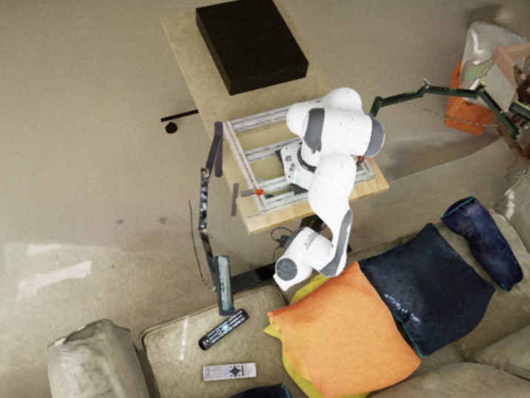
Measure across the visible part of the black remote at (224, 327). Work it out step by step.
Physical size ≈ 21.6 cm
Opposite edges: (199, 347), (246, 312)
Size in pixels = √((246 − 199)² + (347 − 312)²) = 59 px
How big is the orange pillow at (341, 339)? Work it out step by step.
Physical size ≈ 39.7 cm
Opposite edges: (312, 290), (371, 391)
Size in pixels = √((371 − 312)² + (391 − 290)²) = 117 px
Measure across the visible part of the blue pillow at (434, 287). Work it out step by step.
Physical size ≈ 41.3 cm
Opposite edges: (403, 243), (467, 334)
Size in pixels = √((467 − 403)² + (334 − 243)²) = 111 px
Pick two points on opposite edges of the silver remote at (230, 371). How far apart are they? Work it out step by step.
Physical size ≈ 19.7 cm
Opposite edges: (201, 374), (256, 369)
Size in pixels = √((256 − 201)² + (374 − 369)²) = 55 px
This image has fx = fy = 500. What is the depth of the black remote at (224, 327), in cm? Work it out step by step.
Distance from the camera = focal length × physical size / size in pixels = 500 × 21.6 / 59 = 183.1 cm
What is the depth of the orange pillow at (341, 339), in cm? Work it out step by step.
Distance from the camera = focal length × physical size / size in pixels = 500 × 39.7 / 117 = 169.7 cm
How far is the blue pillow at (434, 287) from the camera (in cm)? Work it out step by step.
Distance from the camera = focal length × physical size / size in pixels = 500 × 41.3 / 111 = 186.0 cm
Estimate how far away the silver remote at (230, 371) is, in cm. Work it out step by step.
Distance from the camera = focal length × physical size / size in pixels = 500 × 19.7 / 55 = 179.1 cm
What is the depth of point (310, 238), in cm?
150.3
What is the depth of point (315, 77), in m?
2.234
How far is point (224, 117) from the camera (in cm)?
207.9
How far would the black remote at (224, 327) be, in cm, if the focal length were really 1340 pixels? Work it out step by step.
Distance from the camera = focal length × physical size / size in pixels = 1340 × 21.6 / 59 = 490.6 cm
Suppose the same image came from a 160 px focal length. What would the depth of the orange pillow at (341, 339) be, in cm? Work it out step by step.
Distance from the camera = focal length × physical size / size in pixels = 160 × 39.7 / 117 = 54.3 cm
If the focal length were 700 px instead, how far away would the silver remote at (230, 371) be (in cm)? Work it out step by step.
Distance from the camera = focal length × physical size / size in pixels = 700 × 19.7 / 55 = 250.7 cm
